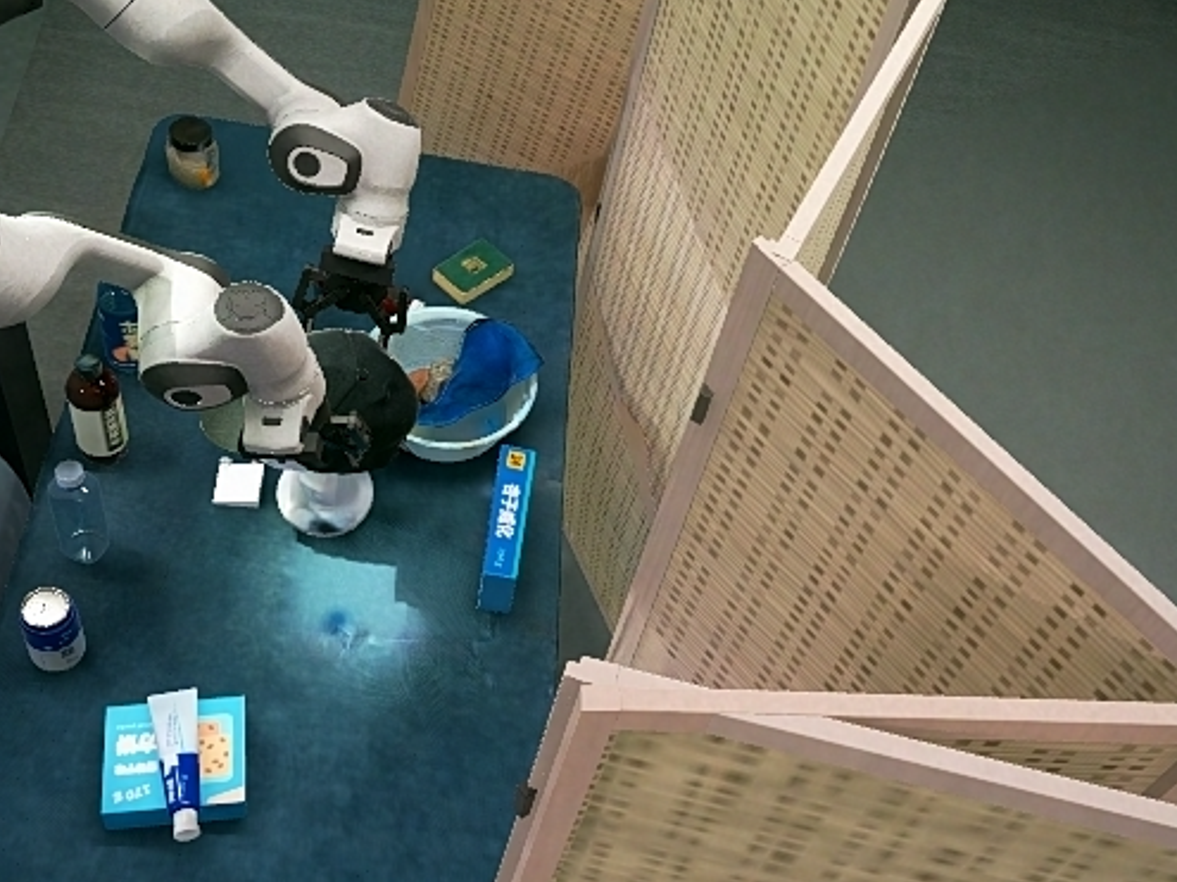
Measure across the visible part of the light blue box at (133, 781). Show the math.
Real span ≈ 14.6 cm
Opposite edges: (127, 706), (138, 826)
Apparent span = sqrt((138 - 127)^2 + (826 - 706)^2) = 121 px
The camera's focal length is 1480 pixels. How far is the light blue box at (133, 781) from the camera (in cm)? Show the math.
Distance = focal length * real span / apparent span = 1480 * 14.6 / 121 = 178.6 cm
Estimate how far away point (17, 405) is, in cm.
229.6
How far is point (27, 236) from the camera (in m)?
1.451
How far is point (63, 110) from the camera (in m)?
3.422
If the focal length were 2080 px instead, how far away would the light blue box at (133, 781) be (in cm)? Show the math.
Distance = focal length * real span / apparent span = 2080 * 14.6 / 121 = 251.0 cm
